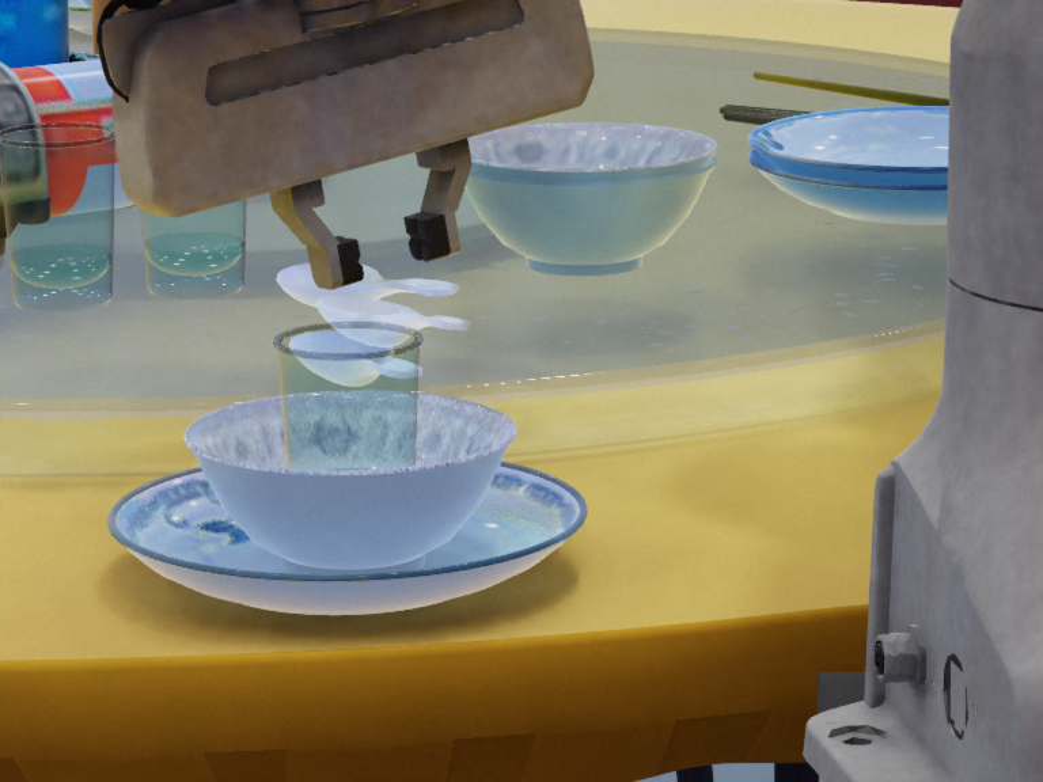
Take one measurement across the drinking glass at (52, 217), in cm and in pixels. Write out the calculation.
Physical size ≈ 4.5 cm
Opposite edges: (5, 217), (113, 217)
Size in pixels = 113 − 5 = 108 px
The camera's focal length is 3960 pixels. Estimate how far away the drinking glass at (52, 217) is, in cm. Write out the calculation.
Depth = focal length × physical size / size in pixels = 3960 × 4.5 / 108 = 165.0 cm
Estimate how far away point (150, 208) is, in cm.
153.7
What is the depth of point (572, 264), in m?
1.70
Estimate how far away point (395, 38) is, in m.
1.56
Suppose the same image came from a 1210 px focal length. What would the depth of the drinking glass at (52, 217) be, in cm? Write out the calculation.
Depth = focal length × physical size / size in pixels = 1210 × 4.5 / 108 = 50.4 cm
